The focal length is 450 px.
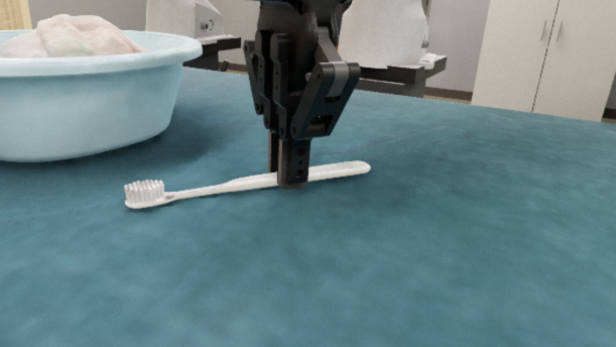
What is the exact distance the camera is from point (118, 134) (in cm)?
36.7

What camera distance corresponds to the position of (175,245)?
0.244 m

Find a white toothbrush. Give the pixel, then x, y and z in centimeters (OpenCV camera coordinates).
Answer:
(147, 195), at (-10.3, 1.4, 28.0)

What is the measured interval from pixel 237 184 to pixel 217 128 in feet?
0.526

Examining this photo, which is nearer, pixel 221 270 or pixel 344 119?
pixel 221 270

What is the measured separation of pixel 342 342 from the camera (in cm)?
18.5

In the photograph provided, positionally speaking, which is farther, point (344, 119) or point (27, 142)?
point (344, 119)

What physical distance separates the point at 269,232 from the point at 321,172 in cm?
8.7

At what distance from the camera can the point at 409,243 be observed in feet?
0.860

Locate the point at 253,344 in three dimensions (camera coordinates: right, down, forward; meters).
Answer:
(-0.022, 0.069, 0.180)

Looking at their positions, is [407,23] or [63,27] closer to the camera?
[63,27]

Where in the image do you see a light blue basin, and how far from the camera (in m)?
(80,121), 0.333 m

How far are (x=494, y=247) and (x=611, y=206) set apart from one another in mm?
123

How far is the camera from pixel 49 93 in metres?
0.310

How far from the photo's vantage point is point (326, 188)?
1.080ft

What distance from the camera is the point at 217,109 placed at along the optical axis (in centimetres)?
52.8

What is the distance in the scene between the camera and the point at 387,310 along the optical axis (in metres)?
0.206

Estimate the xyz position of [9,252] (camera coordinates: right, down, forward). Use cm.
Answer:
(-15.9, 4.2, 22.8)

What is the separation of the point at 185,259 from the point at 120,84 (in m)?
0.176
